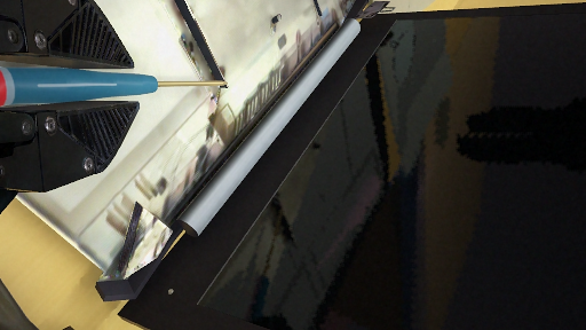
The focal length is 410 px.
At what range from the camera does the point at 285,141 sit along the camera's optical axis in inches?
11.90

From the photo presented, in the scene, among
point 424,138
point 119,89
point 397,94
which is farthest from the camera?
point 397,94

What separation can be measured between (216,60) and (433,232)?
0.171 metres

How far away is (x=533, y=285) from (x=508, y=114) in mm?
120

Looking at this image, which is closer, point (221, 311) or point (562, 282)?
point (562, 282)

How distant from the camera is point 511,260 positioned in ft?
0.607

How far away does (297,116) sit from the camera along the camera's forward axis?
1.059 feet

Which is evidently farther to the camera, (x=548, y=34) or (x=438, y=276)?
(x=548, y=34)

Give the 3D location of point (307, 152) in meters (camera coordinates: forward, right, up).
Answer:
(0.285, 0.010, 0.008)

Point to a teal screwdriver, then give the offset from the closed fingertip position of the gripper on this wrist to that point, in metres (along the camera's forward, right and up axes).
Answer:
[92, 88], offset (-0.004, -0.005, -0.002)

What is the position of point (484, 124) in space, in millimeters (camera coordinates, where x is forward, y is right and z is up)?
(255, 118, 25)

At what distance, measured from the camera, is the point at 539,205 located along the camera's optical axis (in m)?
0.201

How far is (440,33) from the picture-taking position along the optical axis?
1.159 feet

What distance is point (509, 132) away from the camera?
24.4cm

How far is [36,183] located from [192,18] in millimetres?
155

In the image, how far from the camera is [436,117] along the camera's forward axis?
0.895 feet

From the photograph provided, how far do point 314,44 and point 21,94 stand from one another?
0.813 feet

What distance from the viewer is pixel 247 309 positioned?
0.205 meters
